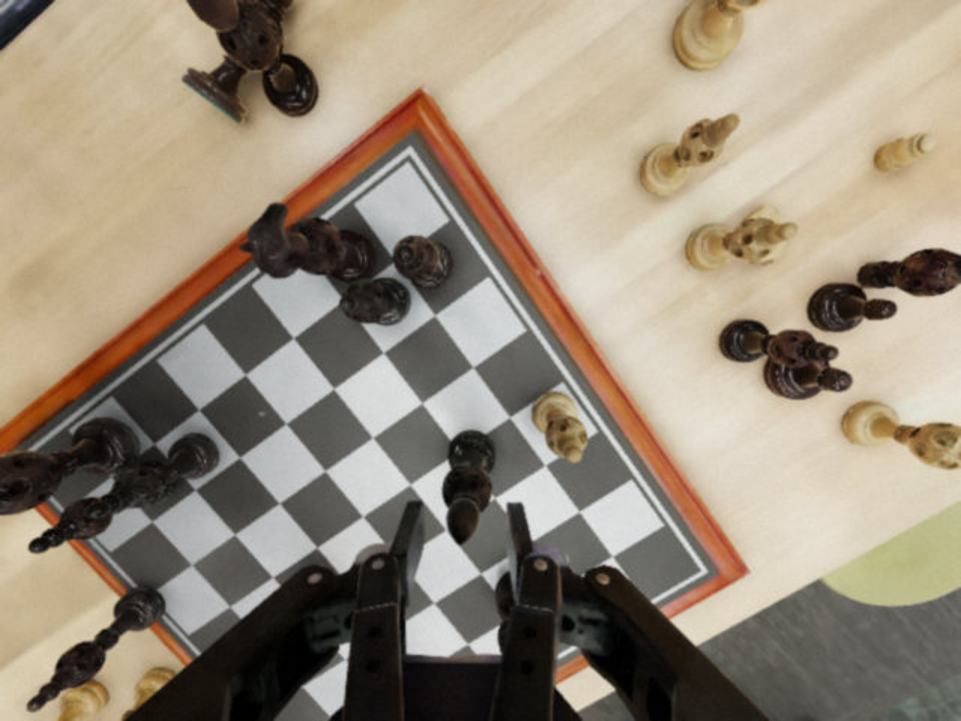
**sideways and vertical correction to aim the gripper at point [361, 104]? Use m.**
0.066 m to the left / 0.211 m up

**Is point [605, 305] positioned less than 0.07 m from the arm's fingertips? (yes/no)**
no

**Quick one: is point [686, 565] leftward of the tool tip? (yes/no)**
no

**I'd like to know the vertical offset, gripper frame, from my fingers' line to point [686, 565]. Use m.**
0.081 m down

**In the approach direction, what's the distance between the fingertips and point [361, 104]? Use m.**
0.100 m

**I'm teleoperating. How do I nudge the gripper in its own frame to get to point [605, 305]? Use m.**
0.088 m to the right / 0.090 m up / 0.095 m forward

